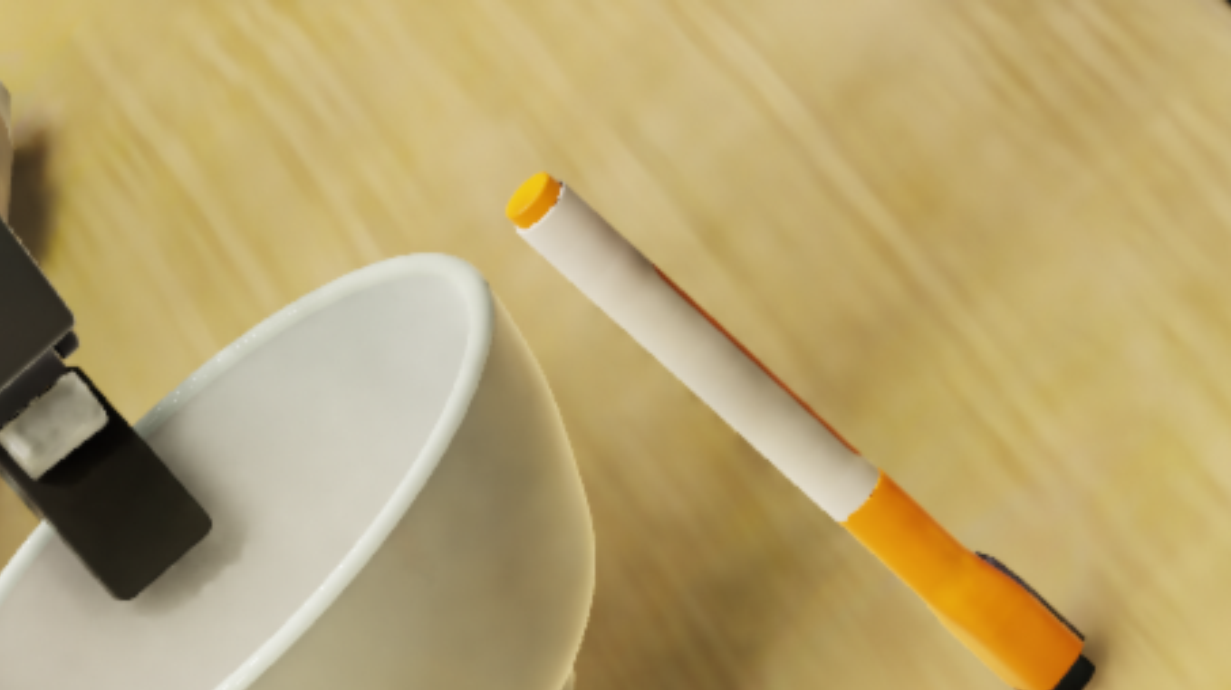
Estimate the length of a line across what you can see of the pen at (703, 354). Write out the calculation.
True size ≈ 7.4 cm
Endpoints: (519, 187), (863, 500)
Apparent size = √((863 - 519)² + (500 - 187)²) = 465 px
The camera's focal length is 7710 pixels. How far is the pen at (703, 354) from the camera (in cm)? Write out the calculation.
Distance = focal length × true size / apparent size = 7710 × 7.4 / 465 = 122.7 cm
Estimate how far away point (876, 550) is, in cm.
119.8
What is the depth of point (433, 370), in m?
1.317
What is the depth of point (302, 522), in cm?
134.1
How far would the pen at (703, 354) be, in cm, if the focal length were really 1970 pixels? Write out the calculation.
Distance = focal length × true size / apparent size = 1970 × 7.4 / 465 = 31.4 cm
